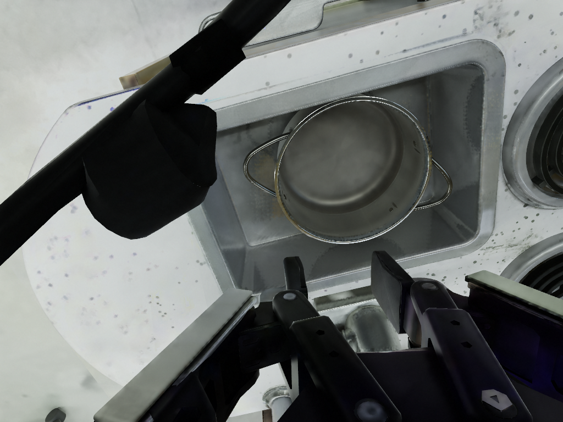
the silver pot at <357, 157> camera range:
342 mm.
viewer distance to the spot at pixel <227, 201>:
344 mm.
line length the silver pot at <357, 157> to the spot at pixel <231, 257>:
154 mm.
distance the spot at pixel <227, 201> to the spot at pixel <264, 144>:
92 mm.
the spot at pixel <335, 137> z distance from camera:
330 mm.
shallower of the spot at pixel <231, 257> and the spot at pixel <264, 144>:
The spot at pixel <264, 144>.
